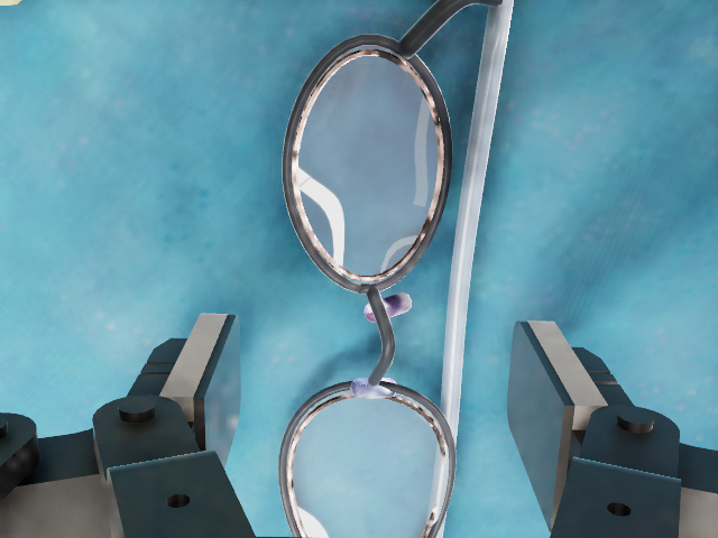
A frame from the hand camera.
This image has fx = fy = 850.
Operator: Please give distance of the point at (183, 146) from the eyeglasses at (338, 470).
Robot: Around 7.4 cm
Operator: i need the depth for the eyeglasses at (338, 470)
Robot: Around 17.9 cm
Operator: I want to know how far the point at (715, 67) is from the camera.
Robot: Around 15.9 cm
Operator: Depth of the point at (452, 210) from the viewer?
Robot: Around 16.7 cm
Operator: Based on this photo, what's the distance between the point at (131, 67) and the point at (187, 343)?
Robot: Around 5.3 cm
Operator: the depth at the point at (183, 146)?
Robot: Around 16.2 cm
